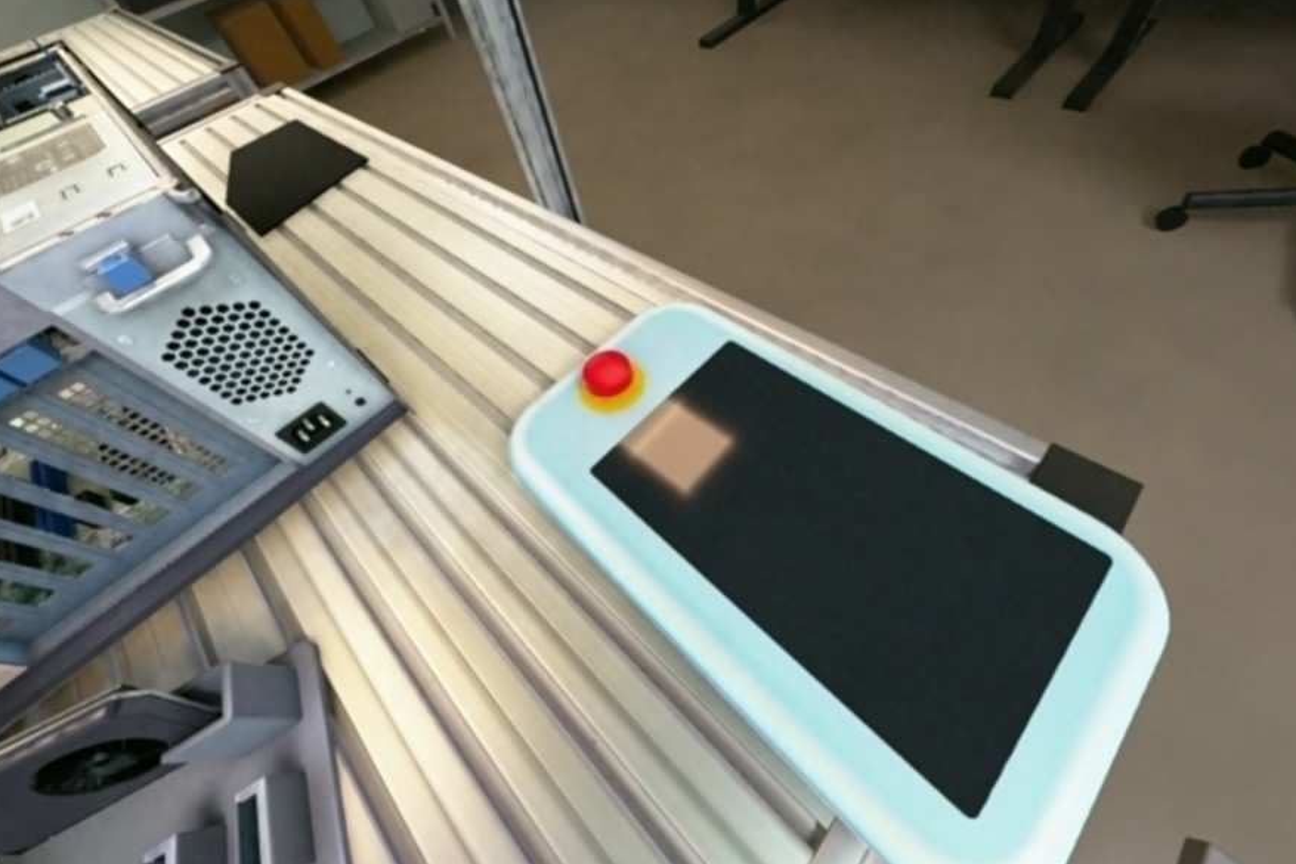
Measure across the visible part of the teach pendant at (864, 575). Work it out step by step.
True size ≈ 14.7 cm
Edge pixels: (730, 704), (987, 459)
Apparent size = sqrt((987 - 730)^2 + (704 - 459)^2) = 355 px
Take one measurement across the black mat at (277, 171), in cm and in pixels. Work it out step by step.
True size ≈ 15.9 cm
Edge pixels: (229, 207), (328, 135)
Apparent size = sqrt((328 - 229)^2 + (207 - 135)^2) = 122 px
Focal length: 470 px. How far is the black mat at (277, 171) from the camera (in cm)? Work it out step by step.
Depth = focal length * true size / apparent size = 470 * 15.9 / 122 = 61.3 cm
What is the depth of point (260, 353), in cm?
25.0
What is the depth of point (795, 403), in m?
0.23
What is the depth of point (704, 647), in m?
0.18
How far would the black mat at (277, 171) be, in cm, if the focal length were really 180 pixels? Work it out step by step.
Depth = focal length * true size / apparent size = 180 * 15.9 / 122 = 23.5 cm
